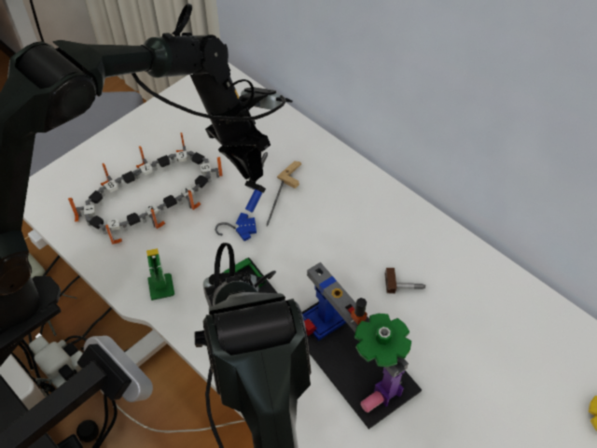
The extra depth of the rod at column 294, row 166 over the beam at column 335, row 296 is 0.33 m.
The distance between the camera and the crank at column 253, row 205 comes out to 1.19 m.
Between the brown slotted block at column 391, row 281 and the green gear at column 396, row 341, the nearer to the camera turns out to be the green gear.
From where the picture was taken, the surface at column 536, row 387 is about 1.22 m away.
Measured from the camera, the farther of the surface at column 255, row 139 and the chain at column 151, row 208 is the chain at column 151, row 208.
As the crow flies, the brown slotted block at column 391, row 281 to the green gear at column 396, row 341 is 0.23 m.
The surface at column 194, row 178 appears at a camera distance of 1.49 m.
